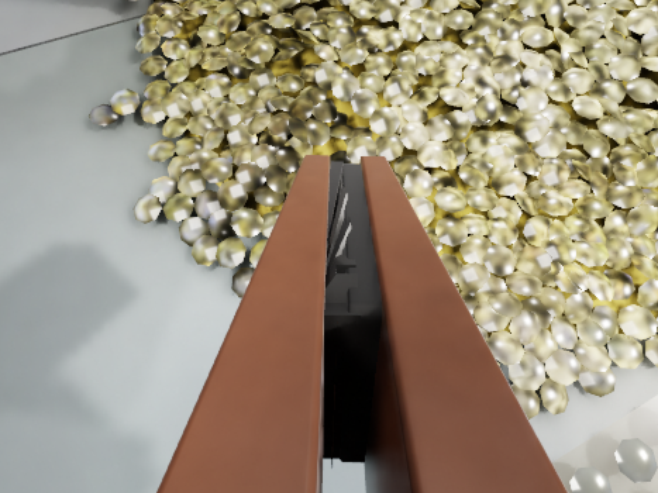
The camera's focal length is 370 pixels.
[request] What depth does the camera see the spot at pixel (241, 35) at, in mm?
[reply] 174
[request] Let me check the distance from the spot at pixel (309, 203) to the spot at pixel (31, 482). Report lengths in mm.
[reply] 163
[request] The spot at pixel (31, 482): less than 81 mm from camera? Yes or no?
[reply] no
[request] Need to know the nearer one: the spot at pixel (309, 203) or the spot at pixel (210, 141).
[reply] spot at pixel (309, 203)
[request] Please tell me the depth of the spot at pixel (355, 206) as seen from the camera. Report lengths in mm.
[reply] 48
